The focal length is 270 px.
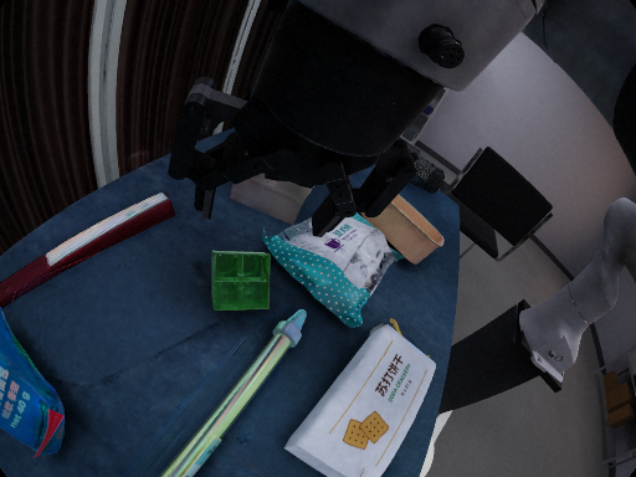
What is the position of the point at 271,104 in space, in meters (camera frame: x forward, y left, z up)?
(0.098, 0.019, 0.053)

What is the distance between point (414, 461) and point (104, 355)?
14.52 inches

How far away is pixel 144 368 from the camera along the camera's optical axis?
0.21 m

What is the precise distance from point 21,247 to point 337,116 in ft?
1.38

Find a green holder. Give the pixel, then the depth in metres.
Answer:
(231, 288), 0.307 metres

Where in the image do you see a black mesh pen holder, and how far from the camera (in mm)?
(439, 181), 690 mm

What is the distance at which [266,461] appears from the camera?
19.6cm

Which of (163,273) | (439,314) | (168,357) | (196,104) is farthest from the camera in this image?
(439,314)

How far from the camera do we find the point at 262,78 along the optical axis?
9.7 cm

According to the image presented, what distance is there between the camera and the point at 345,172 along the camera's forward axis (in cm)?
15.5

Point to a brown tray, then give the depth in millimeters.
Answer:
[410,239], 425 millimeters

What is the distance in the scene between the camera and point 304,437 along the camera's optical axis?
19.2 centimetres

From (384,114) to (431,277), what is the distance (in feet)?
1.47

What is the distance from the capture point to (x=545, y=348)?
0.40 m

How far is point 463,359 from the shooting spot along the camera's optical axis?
1.932ft

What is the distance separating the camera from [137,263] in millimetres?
279

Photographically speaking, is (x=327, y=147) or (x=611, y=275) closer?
(x=327, y=147)

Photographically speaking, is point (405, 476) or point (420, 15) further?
point (405, 476)

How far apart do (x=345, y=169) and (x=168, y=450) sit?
282mm

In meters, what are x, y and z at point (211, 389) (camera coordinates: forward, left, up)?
(0.227, 0.106, -0.151)
